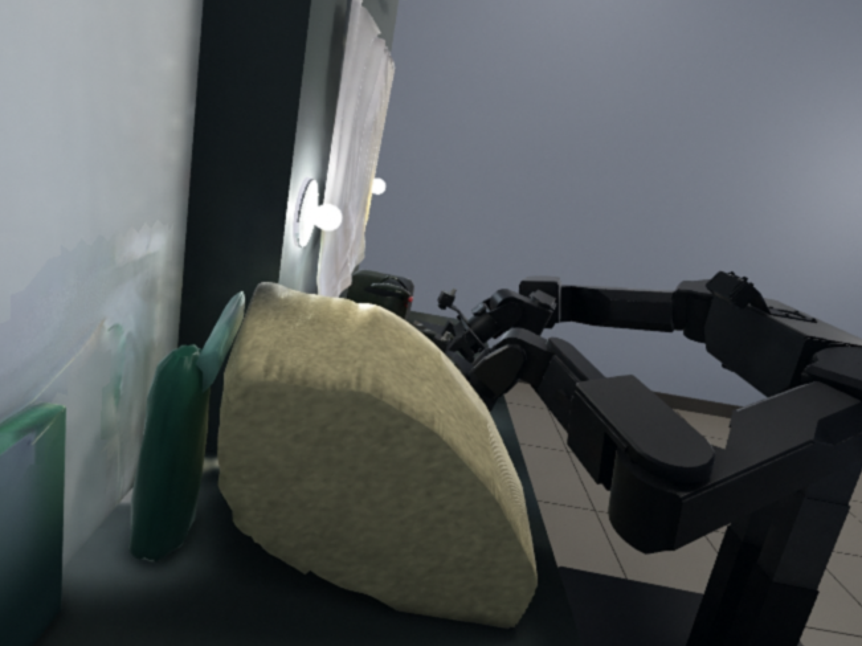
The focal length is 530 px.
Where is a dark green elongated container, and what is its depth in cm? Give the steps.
Pixel: (167, 407)
Edge pixels: (145, 414), (207, 429)
Apparent size = √((207 - 145)² + (429 - 414)²) = 64 px
Physical size ≈ 7.1 cm
Depth = focal length · physical size / apparent size = 530 · 7.1 / 64 = 58.8 cm
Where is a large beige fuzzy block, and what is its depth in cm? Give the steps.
Pixel: (352, 486)
Edge pixels: (222, 392), (526, 513)
Apparent size = √((526 - 222)² + (513 - 392)²) = 327 px
Physical size ≈ 35.2 cm
Depth = focal length · physical size / apparent size = 530 · 35.2 / 327 = 57.1 cm
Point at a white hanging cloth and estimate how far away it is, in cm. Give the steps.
Pixel: (371, 89)
Edge pixels: (340, 292), (372, 18)
Apparent size = √((372 - 340)² + (292 - 18)²) = 276 px
Physical size ≈ 49.4 cm
Depth = focal length · physical size / apparent size = 530 · 49.4 / 276 = 94.9 cm
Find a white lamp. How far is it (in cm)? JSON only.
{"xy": [301, 230], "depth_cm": 74.7}
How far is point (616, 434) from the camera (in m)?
0.570
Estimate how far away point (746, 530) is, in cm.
99.7
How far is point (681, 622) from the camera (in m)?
1.241
